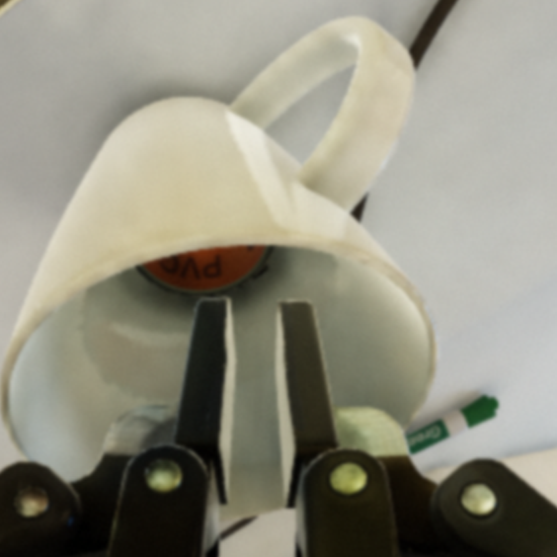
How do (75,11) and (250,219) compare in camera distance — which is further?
(75,11)

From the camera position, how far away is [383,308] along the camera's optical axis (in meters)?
0.10

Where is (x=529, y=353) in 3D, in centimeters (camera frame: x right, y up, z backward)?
(17.9, -5.6, -29.8)

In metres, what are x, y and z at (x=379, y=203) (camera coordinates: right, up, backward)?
(0.043, 0.031, -0.190)

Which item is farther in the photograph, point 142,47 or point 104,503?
point 142,47

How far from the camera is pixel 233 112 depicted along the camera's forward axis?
12.9 centimetres

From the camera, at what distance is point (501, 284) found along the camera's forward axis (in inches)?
9.58

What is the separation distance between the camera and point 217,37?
0.14 metres

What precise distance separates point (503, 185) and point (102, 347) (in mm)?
186

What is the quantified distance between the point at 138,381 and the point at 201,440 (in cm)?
6.5

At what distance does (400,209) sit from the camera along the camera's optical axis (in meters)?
0.20

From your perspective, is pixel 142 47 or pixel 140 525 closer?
pixel 140 525

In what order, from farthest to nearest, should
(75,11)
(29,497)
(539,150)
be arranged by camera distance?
(539,150), (75,11), (29,497)

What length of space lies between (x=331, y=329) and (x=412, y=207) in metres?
0.09

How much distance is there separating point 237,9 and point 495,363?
0.27 metres

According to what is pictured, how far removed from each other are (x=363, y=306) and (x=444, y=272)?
0.13 metres

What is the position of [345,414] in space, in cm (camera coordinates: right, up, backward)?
(1.1, -2.3, -7.5)

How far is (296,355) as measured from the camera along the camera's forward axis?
83 mm

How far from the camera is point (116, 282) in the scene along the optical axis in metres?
0.15

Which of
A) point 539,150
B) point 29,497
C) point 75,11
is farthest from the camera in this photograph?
point 539,150

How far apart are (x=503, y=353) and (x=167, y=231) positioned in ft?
0.94

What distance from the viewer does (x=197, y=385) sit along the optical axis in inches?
2.97

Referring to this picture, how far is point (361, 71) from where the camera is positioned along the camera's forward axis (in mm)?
75
